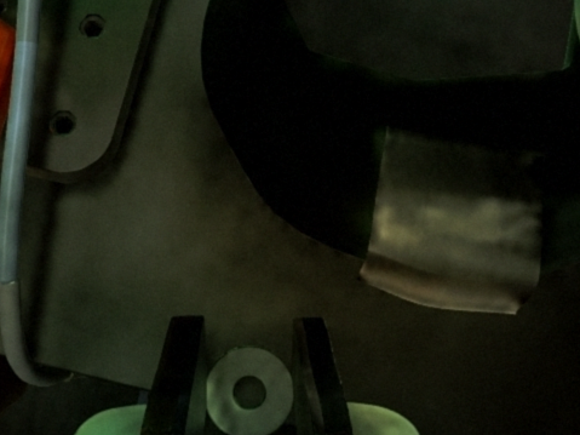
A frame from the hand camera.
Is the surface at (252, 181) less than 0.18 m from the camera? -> yep
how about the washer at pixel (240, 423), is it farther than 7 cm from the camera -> yep
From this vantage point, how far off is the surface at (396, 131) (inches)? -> 5.7 in
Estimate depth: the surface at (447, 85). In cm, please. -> 14.9 cm
